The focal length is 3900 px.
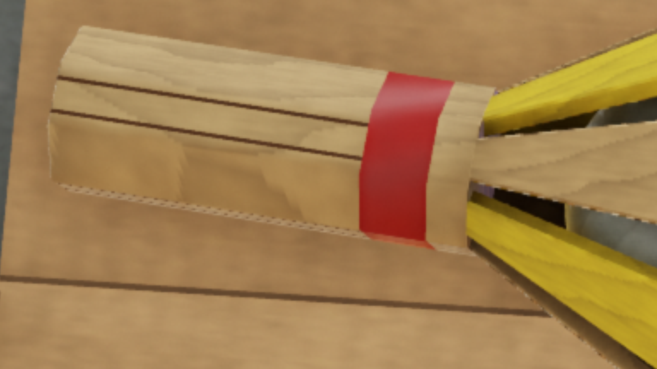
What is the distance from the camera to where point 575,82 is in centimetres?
44.4

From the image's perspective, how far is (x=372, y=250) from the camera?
501 mm

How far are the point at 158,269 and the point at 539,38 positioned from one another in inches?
2.28

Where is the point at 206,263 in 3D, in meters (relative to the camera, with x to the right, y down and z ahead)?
(-0.016, 0.010, 0.502)

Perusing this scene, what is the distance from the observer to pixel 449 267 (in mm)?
500

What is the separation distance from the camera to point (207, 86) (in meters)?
0.455

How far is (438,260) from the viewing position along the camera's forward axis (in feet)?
1.643

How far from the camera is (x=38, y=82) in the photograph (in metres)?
0.508

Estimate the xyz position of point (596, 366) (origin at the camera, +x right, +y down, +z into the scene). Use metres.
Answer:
(0.034, 0.023, 0.493)

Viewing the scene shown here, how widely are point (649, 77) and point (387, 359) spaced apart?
73 mm

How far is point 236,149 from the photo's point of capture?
453 millimetres

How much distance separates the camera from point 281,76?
0.456 m

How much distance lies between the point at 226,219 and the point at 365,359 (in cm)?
2.7

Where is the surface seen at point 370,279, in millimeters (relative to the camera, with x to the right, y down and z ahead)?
(5, 12, 500)

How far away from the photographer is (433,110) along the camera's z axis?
450 millimetres
